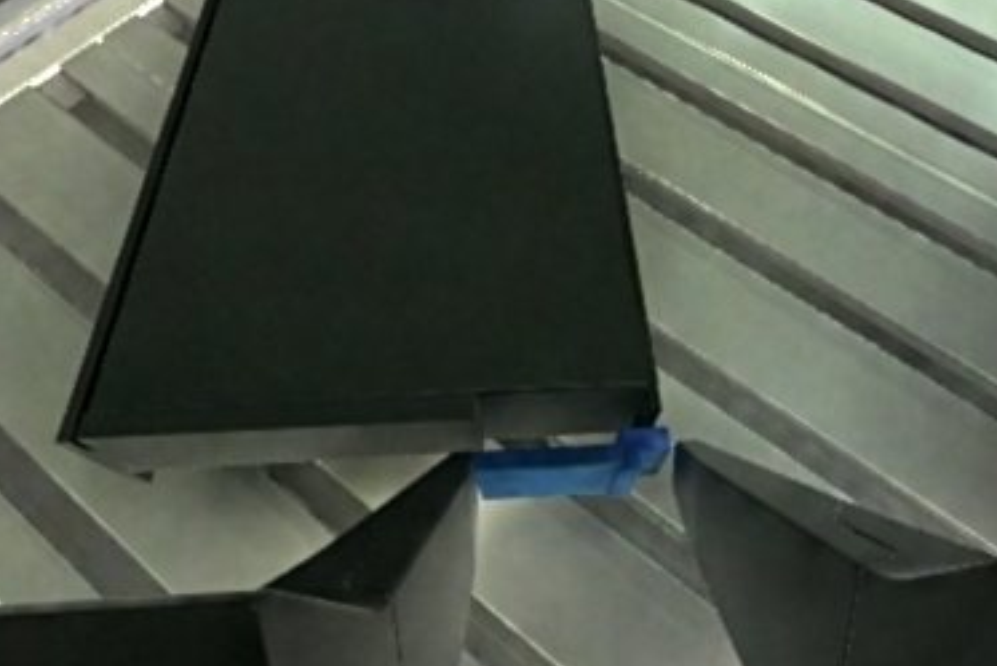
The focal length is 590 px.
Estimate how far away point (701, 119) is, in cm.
18.2
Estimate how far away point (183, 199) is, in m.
0.126
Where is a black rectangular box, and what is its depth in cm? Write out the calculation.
Location: (429, 151)
Opposite edges: (125, 230), (630, 218)
Apparent span = sqrt((630 - 125)^2 + (230 - 218)^2) = 505 px
True span ≈ 10.6 cm
Distance from the camera = focal length * true span / apparent span = 590 * 10.6 / 505 = 12.4 cm
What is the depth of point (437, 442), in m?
0.111
